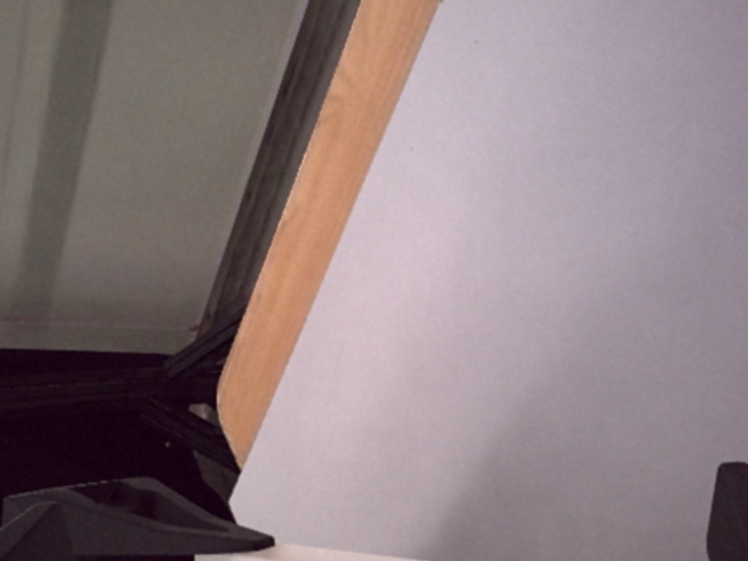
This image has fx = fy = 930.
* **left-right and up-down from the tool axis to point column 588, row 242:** right: 0.099 metres and down: 0.081 metres
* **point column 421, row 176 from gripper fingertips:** 0.375 metres
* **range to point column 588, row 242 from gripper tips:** 0.289 metres
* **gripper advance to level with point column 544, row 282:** 0.271 metres
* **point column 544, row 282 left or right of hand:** right
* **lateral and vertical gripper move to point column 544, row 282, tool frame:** right: 0.085 metres and down: 0.106 metres
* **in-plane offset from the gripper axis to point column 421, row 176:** right: 0.039 metres and down: 0.091 metres
